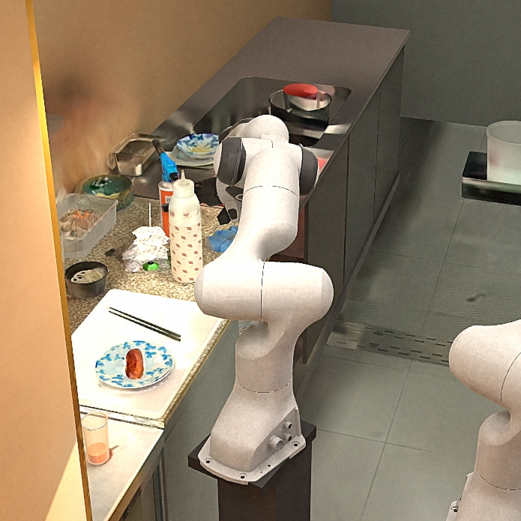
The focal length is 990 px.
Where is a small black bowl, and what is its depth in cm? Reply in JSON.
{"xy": [91, 289], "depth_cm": 238.5}
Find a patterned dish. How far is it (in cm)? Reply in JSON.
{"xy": [196, 148], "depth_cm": 315.9}
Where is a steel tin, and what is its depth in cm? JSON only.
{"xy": [132, 150], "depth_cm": 311.1}
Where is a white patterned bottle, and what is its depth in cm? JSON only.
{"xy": [184, 264], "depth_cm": 244.3}
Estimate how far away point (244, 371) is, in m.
1.876
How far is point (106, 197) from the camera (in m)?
2.780
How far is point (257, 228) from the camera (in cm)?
184.6
